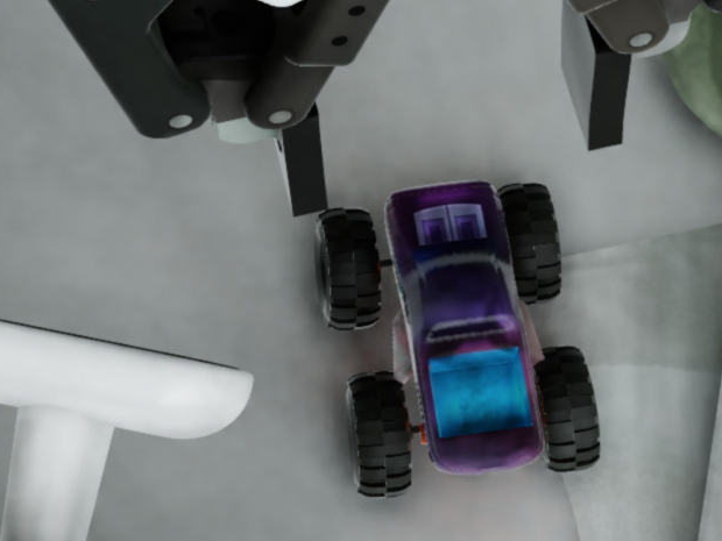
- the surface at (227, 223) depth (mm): 617
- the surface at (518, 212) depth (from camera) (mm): 587
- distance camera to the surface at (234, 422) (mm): 595
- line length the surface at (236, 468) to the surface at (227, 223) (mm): 60
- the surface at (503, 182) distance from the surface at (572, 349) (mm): 60
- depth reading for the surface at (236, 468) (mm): 590
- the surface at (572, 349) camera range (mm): 576
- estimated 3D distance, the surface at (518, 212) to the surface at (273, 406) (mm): 70
